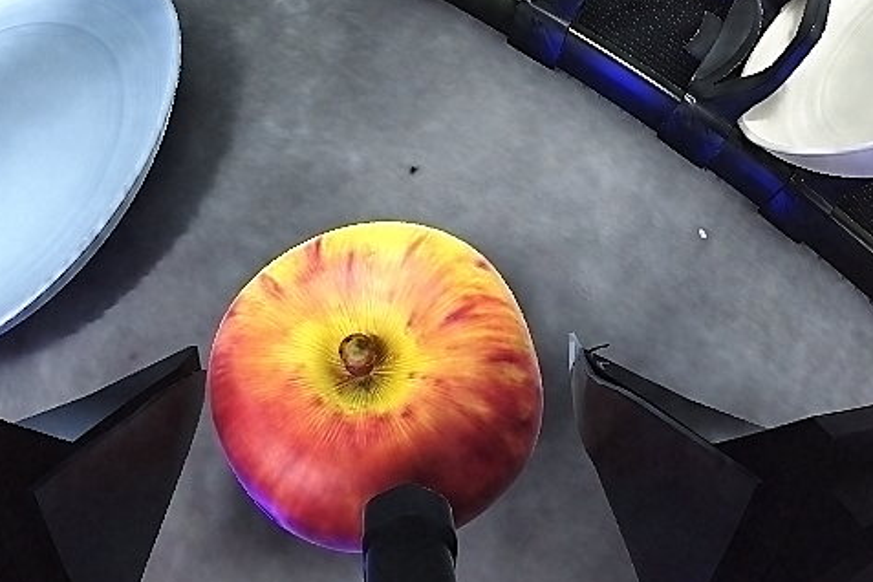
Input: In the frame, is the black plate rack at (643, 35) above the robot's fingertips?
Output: yes
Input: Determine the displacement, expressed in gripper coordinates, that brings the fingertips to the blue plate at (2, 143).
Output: 148 mm left, 48 mm up and 74 mm forward
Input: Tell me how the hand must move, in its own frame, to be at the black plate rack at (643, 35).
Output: 111 mm right, 86 mm up and 111 mm forward
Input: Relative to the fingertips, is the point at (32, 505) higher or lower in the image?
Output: lower
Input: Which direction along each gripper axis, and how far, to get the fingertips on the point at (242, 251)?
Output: 44 mm left, 13 mm up and 50 mm forward
